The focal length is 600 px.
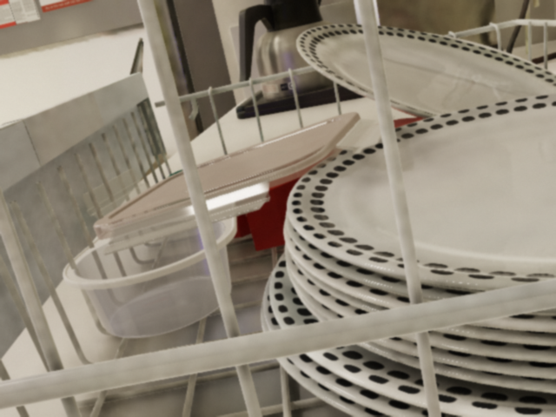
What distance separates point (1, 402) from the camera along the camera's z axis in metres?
0.128

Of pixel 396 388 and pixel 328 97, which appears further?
pixel 328 97

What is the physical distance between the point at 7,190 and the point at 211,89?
36.0cm

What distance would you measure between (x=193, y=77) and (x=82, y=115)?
3.331ft

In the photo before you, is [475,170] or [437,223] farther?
[475,170]

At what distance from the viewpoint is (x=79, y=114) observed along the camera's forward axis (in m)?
0.416

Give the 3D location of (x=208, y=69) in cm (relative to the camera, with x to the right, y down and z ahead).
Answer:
(-16.1, -32.3, 139.3)

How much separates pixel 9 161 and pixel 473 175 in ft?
0.770

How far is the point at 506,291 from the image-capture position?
127 millimetres

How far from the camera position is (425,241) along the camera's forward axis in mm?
236

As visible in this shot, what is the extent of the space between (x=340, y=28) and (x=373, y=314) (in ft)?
1.632

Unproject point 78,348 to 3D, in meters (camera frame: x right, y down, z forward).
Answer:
(-0.106, 0.075, 0.319)

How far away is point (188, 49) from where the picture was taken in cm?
138.6

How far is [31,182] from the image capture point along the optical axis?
0.353 m

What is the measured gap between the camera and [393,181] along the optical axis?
13.4 cm

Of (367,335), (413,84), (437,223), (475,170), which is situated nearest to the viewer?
(367,335)

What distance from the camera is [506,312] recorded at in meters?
0.126
